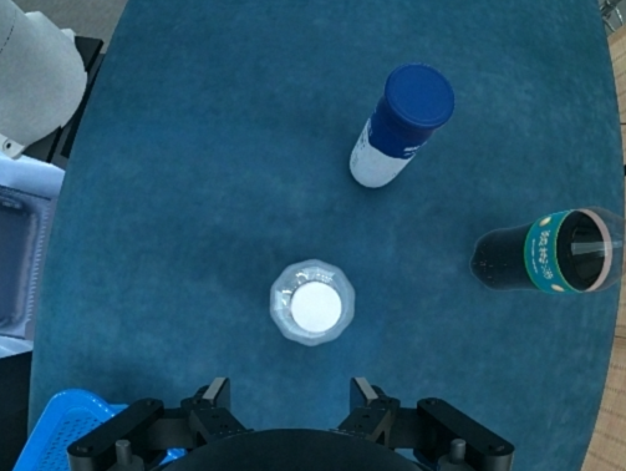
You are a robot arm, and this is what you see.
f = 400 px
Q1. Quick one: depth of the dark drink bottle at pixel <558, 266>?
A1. I'd say 0.243 m.

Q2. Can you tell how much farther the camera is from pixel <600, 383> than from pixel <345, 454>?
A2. Something like 0.335 m.

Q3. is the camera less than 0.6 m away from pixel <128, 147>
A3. yes

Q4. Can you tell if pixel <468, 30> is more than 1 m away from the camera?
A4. no

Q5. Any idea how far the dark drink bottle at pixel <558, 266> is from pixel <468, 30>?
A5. About 0.345 m.

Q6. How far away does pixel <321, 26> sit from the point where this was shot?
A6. Roughly 0.426 m from the viewpoint.

